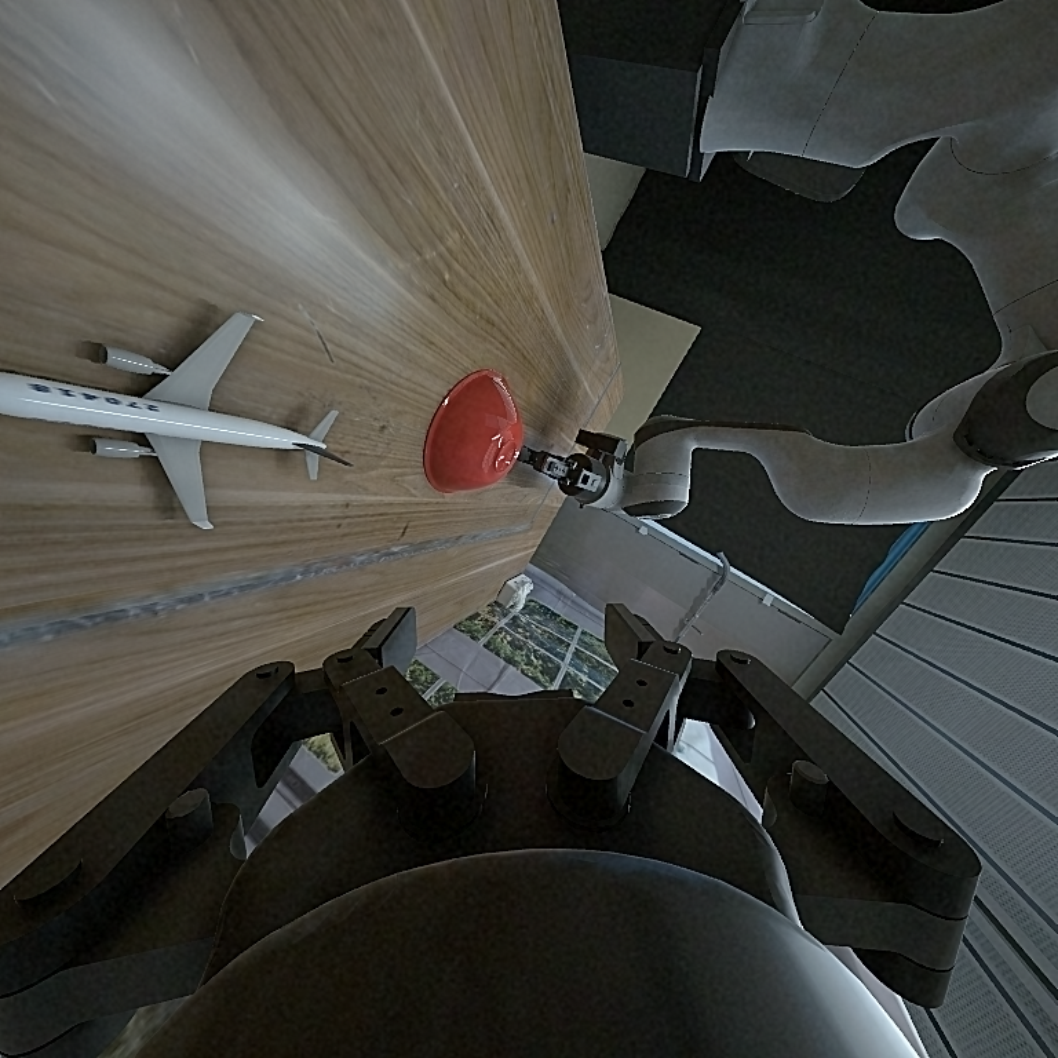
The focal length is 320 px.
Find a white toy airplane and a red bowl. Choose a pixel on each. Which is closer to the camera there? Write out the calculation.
White toy airplane: at (181, 393), depth ≈ 16.2 cm
Red bowl: at (478, 426), depth ≈ 34.8 cm
Compare the depths: 16.2 < 34.8
Closer: white toy airplane
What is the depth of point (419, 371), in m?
0.291
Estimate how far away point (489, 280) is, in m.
0.303
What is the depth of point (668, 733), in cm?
8.1
